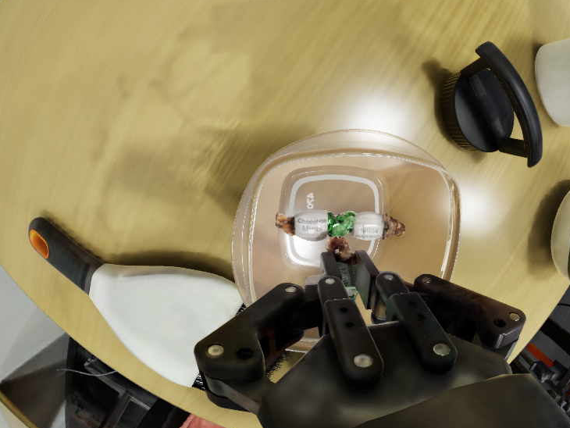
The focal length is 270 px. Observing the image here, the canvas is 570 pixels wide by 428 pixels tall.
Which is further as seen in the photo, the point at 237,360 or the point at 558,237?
the point at 558,237

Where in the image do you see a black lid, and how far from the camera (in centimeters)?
[468,95], 15.0 centimeters

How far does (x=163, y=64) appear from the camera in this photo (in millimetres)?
168

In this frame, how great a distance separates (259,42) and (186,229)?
15.1 cm

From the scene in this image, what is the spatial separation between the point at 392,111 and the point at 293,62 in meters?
0.079

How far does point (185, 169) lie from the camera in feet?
0.618

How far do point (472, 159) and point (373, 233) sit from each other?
0.369 feet

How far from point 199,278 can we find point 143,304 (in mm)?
58

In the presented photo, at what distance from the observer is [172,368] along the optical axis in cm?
21.0

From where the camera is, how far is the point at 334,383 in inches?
2.57

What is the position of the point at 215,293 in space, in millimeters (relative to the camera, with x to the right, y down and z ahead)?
(-51, 58, 188)

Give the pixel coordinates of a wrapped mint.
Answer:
[363,222]

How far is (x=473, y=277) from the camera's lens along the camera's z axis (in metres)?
0.210

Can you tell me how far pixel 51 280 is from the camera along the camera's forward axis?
0.718 feet

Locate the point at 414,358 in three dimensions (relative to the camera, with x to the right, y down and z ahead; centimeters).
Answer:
(4.1, 4.6, 7.0)

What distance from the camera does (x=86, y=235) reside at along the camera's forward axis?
0.203 m

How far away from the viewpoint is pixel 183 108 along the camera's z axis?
0.581 ft

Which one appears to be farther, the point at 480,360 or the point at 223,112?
the point at 223,112

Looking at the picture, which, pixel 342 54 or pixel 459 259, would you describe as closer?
pixel 342 54
